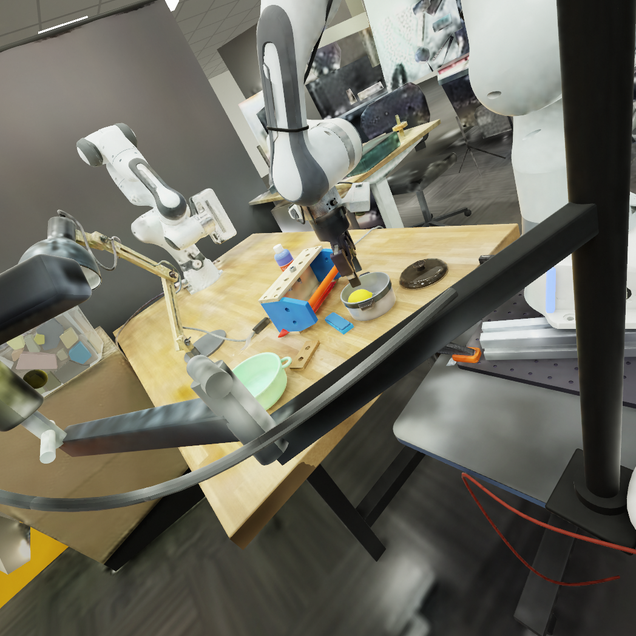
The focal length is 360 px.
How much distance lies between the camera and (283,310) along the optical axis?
2.918ft

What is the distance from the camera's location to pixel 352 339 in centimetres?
80.1

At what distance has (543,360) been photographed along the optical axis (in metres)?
0.517

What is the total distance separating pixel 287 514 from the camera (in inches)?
55.79

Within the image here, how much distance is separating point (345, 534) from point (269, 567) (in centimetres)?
30.5

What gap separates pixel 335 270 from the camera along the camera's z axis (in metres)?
0.980

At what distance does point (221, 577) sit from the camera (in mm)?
1337

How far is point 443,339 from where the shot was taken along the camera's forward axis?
0.609 feet

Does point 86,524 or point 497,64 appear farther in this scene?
point 86,524

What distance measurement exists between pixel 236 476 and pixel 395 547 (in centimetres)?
78.5

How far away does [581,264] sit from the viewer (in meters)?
0.217

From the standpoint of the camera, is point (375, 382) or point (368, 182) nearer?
point (375, 382)

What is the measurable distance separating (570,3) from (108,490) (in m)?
1.808

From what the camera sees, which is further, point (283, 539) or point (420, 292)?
point (283, 539)

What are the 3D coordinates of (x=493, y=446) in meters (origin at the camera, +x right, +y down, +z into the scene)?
(0.231, 0.170, 0.464)

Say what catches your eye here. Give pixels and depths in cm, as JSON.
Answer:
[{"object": "desk lamp", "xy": [57, 240], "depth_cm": 79.5}, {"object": "black pot lid", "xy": [421, 269], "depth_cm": 86.2}]

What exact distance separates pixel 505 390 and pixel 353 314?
39.1 centimetres

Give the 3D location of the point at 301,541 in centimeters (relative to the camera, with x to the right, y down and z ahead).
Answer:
(-5.7, 81.5, 130.1)
